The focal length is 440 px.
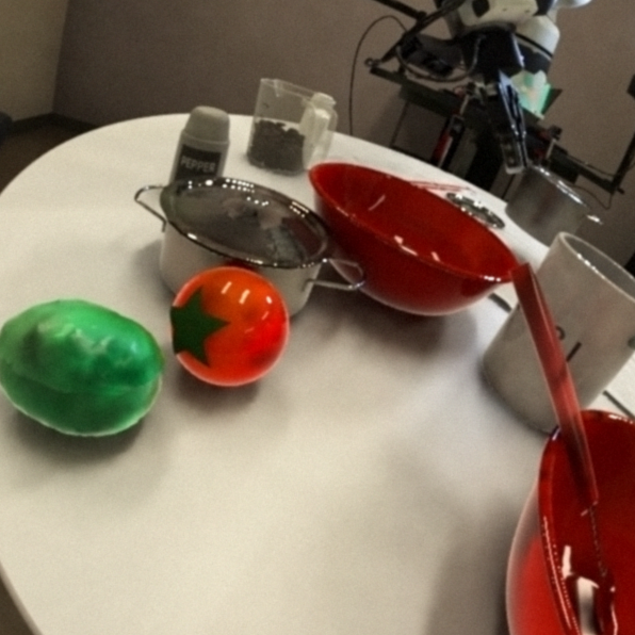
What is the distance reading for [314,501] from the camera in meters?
0.154

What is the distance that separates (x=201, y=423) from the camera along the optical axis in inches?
6.45

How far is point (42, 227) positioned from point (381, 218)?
0.261 meters

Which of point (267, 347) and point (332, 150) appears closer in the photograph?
point (267, 347)

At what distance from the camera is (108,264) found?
0.720ft

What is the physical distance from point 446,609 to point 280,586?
2.53 inches

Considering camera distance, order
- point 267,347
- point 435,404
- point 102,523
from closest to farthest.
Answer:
point 102,523 < point 267,347 < point 435,404

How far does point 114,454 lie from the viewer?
13.7 centimetres

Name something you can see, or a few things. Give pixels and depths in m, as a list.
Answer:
- metal cookware (297, 231): 0.235 m
- red bowl (359, 225): 0.230 m
- steel pot (544, 221): 0.439 m
- red spoon (580, 449): 0.136 m
- toy tomato (216, 344): 0.153 m

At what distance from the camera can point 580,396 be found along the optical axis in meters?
0.221

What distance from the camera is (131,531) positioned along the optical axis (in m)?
0.118

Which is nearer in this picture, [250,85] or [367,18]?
[367,18]

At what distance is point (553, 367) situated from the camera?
0.137m

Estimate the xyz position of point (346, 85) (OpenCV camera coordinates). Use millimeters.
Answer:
(163, -1110, 1891)

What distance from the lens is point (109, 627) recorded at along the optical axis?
0.300ft

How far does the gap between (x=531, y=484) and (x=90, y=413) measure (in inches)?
8.17

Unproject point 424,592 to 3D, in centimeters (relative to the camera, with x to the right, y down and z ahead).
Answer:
(4.2, 10.1, 13.6)

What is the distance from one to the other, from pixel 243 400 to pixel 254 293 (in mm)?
50
